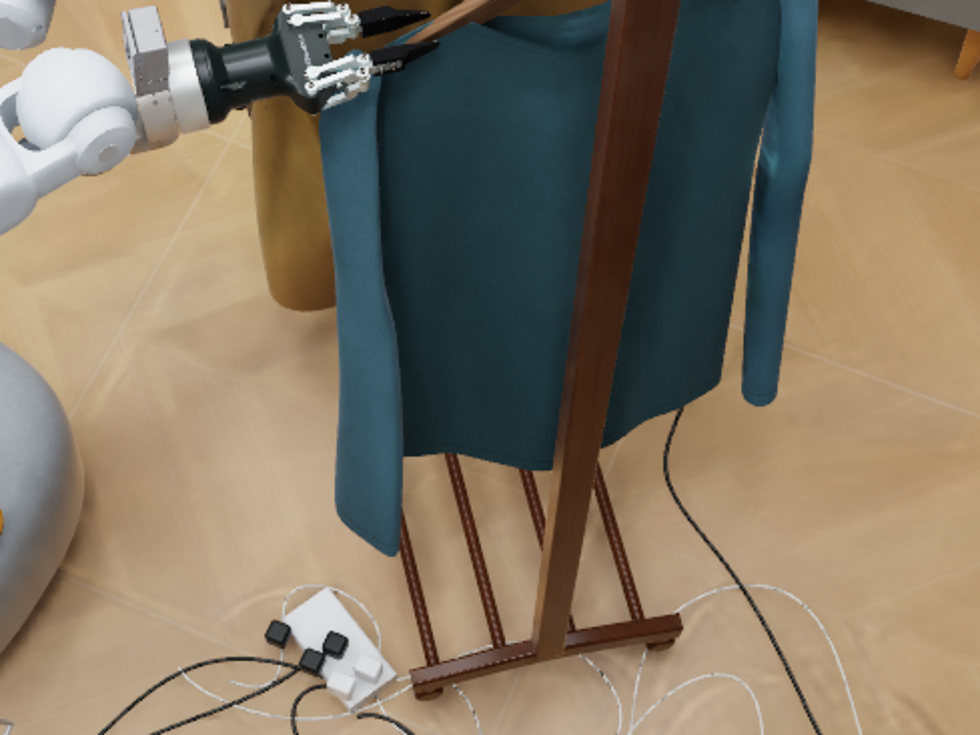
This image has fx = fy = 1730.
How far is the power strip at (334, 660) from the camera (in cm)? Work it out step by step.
True size ≈ 17.3 cm
Edge pixels: (294, 611), (368, 702)
Apparent size = √((368 - 294)² + (702 - 611)²) = 117 px
Depth = focal length · true size / apparent size = 1730 · 17.3 / 117 = 255.8 cm
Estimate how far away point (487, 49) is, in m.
1.472
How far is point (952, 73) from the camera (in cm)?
295.3
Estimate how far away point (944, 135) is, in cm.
290.1
